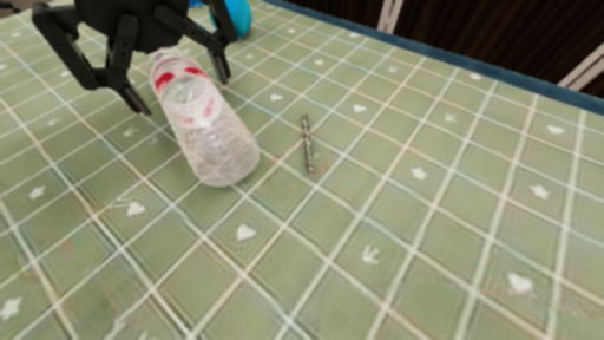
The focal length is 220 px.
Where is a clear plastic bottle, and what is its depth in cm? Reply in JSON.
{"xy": [190, 108], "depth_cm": 19.2}
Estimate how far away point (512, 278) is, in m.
0.170
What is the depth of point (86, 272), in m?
0.178
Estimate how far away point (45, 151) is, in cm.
24.6
